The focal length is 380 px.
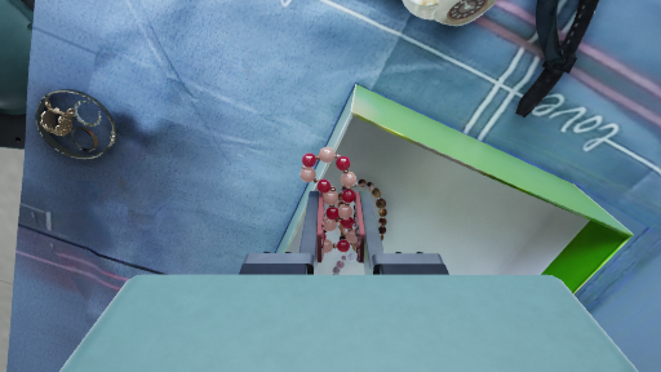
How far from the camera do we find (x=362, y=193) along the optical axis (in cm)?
20.3

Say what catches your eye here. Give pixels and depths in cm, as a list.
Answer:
- thin metal bangle (38, 120): 30.5 cm
- brown bead bracelet (382, 206): 32.1 cm
- black wristwatch (551, 72): 27.0 cm

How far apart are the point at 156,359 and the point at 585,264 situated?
0.950ft

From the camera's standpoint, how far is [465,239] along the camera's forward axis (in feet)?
1.131

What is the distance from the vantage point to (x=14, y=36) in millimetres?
694

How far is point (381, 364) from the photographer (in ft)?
0.314

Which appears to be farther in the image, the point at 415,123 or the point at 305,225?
the point at 415,123

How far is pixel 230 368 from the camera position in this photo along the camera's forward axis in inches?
3.73

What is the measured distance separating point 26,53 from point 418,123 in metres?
0.799

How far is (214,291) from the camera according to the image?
120 mm

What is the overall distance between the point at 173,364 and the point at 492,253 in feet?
1.043

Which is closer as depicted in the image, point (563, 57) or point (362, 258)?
point (362, 258)

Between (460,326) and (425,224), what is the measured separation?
0.777ft

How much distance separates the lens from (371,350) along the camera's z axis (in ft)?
0.327

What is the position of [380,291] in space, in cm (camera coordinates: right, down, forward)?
(1.6, 3.3, 12.0)

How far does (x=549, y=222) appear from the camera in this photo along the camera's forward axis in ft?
1.062

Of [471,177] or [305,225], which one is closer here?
[305,225]

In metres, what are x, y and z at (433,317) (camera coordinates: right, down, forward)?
(0.030, 0.038, 0.110)
